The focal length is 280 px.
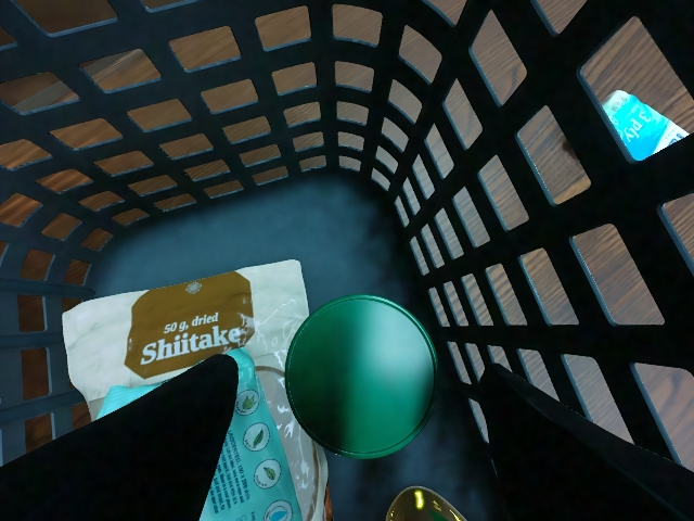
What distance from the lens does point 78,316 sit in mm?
169

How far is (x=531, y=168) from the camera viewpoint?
8.6 cm

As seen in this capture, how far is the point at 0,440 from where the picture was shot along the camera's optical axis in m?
0.134

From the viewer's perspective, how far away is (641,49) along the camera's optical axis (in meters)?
0.286

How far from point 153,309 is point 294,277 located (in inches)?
3.55

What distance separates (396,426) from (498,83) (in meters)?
0.322

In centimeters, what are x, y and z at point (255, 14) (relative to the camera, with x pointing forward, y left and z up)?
(10.9, 3.6, 9.6)

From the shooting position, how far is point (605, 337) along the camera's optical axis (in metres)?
0.078

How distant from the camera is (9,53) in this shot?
99 millimetres

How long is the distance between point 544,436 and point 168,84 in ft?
0.585

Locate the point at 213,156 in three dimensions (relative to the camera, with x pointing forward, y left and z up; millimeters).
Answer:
(169, 81, 62)

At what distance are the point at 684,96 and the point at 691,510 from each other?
1.368 feet

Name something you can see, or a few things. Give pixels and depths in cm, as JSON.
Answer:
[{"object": "grey plastic basket", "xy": [324, 210], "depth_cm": 22.5}]

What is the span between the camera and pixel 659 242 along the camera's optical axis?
0.198ft

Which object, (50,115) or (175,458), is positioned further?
(50,115)

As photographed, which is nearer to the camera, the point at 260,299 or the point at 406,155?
the point at 406,155

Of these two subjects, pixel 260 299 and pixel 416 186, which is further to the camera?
pixel 260 299

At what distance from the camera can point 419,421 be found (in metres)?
0.117
